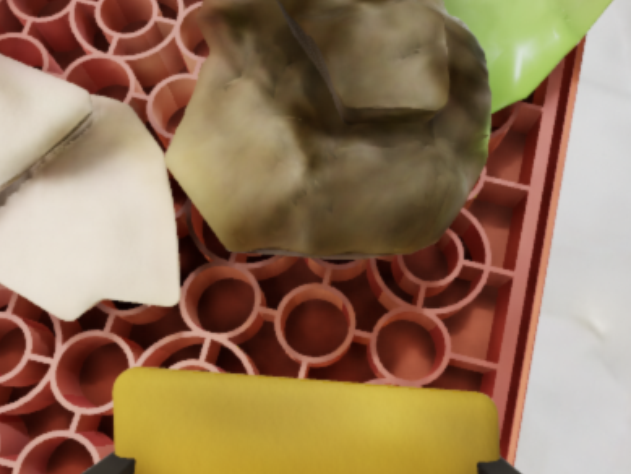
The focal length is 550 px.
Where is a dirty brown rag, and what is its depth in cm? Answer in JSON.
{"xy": [346, 138], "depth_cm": 17.2}
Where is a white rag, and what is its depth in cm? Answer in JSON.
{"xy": [72, 226], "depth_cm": 18.8}
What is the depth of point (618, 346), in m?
0.844
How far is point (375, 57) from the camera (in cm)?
16.3
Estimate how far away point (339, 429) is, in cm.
9.3
